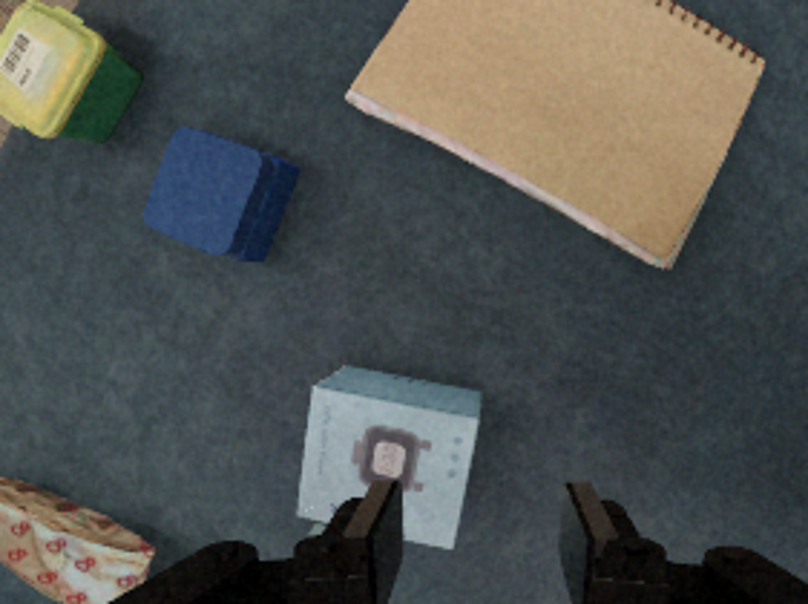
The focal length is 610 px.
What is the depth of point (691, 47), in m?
0.311
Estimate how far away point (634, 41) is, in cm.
31.3
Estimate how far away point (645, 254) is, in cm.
33.1
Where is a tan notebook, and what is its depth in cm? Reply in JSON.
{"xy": [573, 79], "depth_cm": 31.8}
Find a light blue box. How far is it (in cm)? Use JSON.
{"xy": [369, 447], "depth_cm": 28.9}
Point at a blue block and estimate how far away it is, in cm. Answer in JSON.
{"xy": [231, 211], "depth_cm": 29.2}
